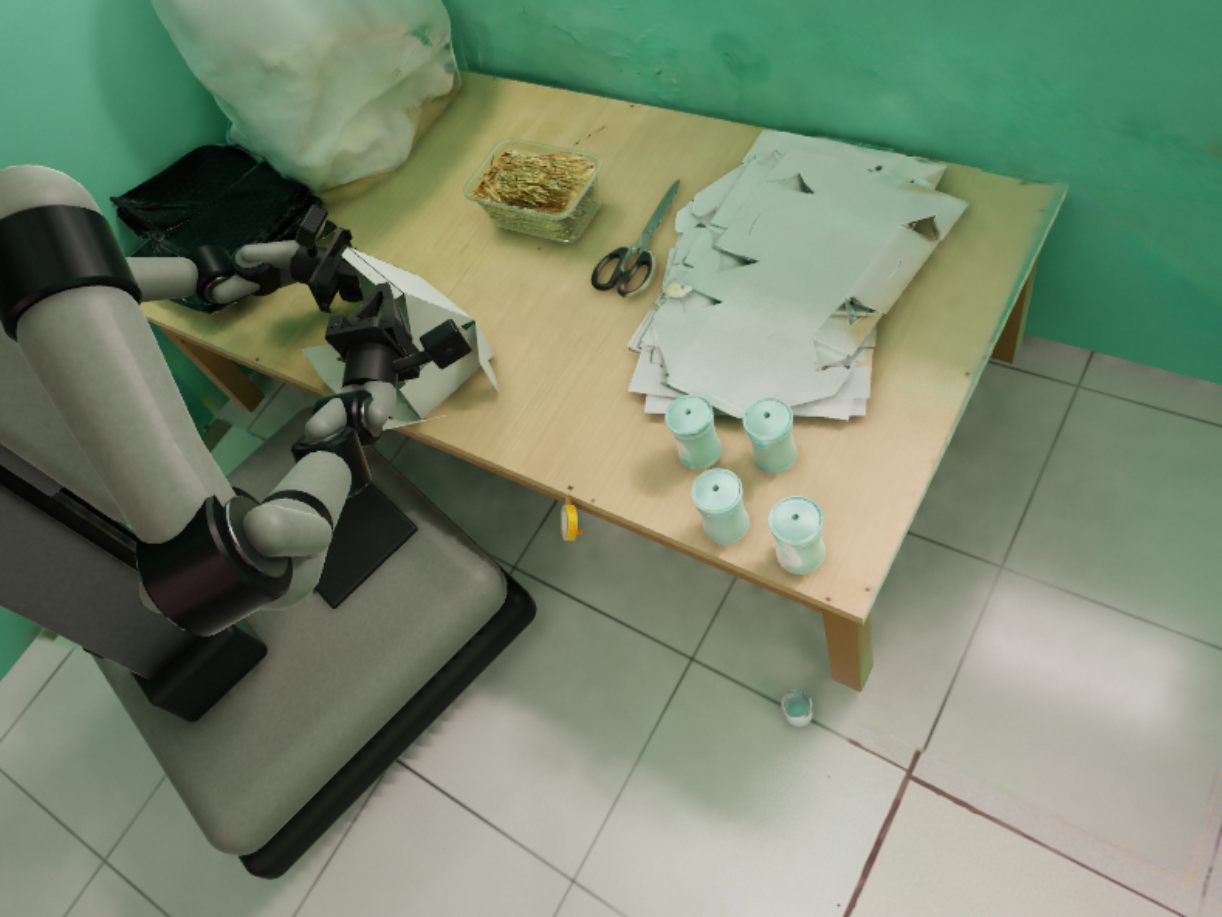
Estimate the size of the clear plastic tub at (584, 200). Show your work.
Physical span ≈ 18.3 cm
Edges: (474, 173), (600, 203)
Span in the image = sqrt((600 - 474)^2 + (203 - 173)^2) = 130 px
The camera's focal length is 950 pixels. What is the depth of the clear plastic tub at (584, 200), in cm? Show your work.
Depth = focal length * physical span / span in the image = 950 * 18.3 / 130 = 133.7 cm
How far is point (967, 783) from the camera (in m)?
1.12
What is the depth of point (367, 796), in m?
1.30
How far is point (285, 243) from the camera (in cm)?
128.1
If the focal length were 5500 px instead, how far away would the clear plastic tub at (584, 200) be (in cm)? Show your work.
Depth = focal length * physical span / span in the image = 5500 * 18.3 / 130 = 774.2 cm
